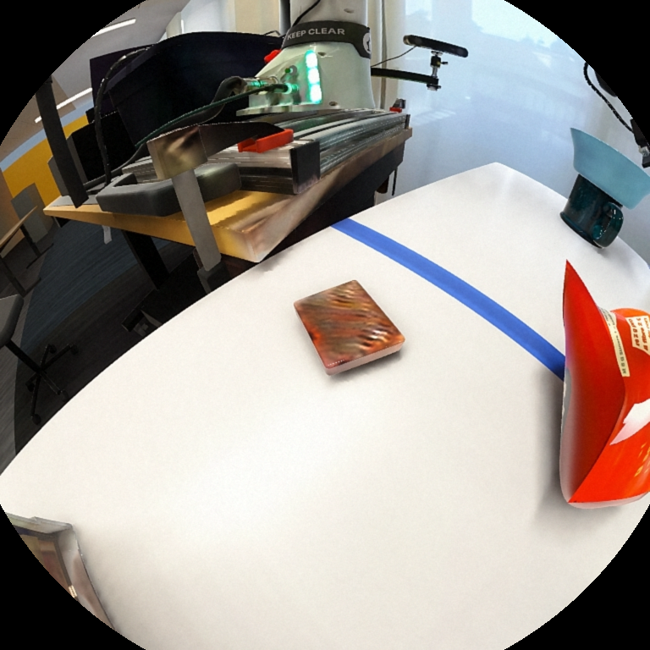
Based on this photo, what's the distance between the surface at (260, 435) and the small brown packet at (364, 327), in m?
0.072
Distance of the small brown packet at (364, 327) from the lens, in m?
0.126
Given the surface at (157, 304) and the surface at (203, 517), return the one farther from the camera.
surface at (157, 304)
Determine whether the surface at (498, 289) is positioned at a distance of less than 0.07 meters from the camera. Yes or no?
No
